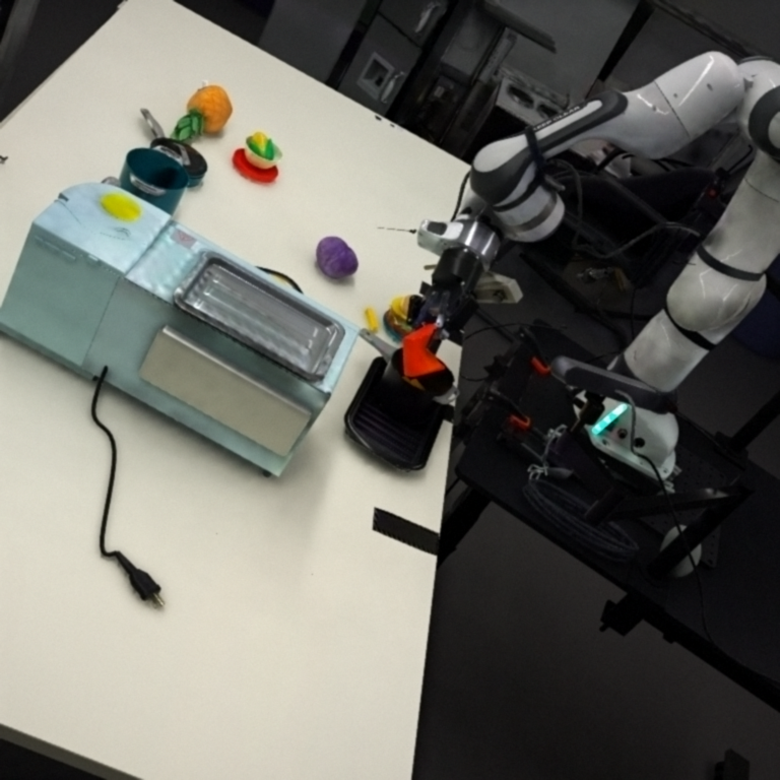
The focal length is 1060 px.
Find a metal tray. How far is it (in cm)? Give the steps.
Position in the image: (206, 276)
Opposite edges: (187, 273), (335, 356)
Span in pixels = sqrt((335 - 187)^2 + (356 - 273)^2) = 170 px
Physical span ≈ 23.0 cm
Depth = focal length * physical span / span in pixels = 1060 * 23.0 / 170 = 143.4 cm
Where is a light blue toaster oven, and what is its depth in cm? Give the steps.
Position in the image: (117, 267)
Opposite edges: (26, 238), (326, 404)
Span in pixels = sqrt((326 - 26)^2 + (404 - 238)^2) = 343 px
Physical span ≈ 44.8 cm
Depth = focal length * physical span / span in pixels = 1060 * 44.8 / 343 = 138.4 cm
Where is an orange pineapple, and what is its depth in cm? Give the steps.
Position in the image: (211, 101)
Opposite edges: (186, 107), (222, 127)
Span in pixels = sqrt((222 - 186)^2 + (127 - 107)^2) = 41 px
Physical span ≈ 7.8 cm
Depth = focal length * physical span / span in pixels = 1060 * 7.8 / 41 = 201.7 cm
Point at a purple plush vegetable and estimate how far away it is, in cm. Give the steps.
Position in the image: (329, 259)
Opposite edges: (329, 236), (342, 277)
Span in pixels = sqrt((342 - 329)^2 + (277 - 236)^2) = 43 px
Physical span ≈ 7.9 cm
Depth = focal length * physical span / span in pixels = 1060 * 7.9 / 43 = 194.7 cm
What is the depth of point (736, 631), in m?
1.84
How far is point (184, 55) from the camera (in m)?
2.34
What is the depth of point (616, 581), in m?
1.79
